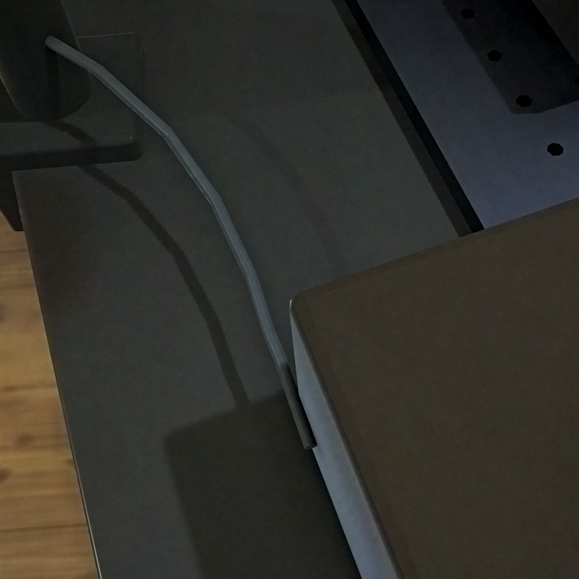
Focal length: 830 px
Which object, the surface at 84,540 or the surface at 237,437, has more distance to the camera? surface at 84,540
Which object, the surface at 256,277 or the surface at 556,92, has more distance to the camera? surface at 556,92
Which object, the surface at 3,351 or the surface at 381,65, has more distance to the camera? surface at 3,351
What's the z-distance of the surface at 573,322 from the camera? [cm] 19.5
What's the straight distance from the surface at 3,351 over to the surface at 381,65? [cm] 106.8
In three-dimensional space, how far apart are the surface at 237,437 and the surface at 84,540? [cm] 95.1
